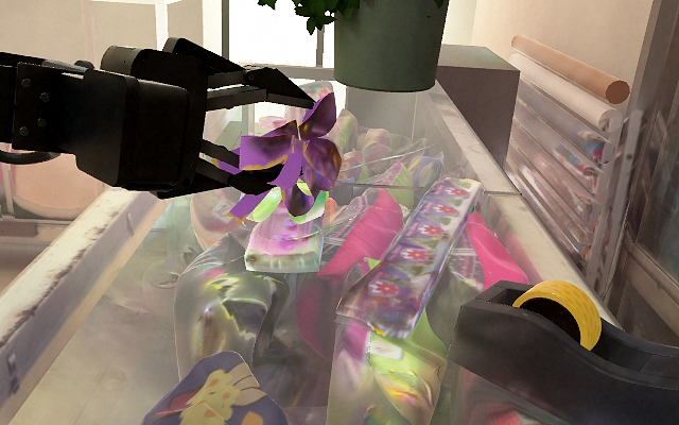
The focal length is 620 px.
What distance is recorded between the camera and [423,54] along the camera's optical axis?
3.925 feet

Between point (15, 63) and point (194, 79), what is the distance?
0.107 meters

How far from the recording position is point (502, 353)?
0.382 meters

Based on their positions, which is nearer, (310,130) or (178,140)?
(178,140)

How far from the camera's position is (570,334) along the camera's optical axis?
37.6cm

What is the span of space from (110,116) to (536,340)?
261 mm

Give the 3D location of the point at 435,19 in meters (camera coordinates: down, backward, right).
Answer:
(-0.364, -1.180, 0.181)

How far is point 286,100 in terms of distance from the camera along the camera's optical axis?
419 millimetres

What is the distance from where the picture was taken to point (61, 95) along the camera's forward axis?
292mm

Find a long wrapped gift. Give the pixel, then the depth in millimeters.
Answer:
(445, 216), 608 millimeters

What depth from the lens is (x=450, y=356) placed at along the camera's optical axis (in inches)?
16.02

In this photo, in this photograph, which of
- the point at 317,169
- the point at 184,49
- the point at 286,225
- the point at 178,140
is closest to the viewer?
the point at 178,140

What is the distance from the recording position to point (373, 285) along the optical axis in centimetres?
47.3

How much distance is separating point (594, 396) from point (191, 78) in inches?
11.43

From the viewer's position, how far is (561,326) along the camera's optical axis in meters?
0.379

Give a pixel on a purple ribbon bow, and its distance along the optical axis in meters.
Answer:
(319, 118), 0.428 meters

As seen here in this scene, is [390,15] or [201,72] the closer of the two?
[201,72]

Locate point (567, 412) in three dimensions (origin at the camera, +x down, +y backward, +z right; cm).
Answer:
(11.6, -36.1, 13.2)

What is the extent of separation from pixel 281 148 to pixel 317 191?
0.260 ft
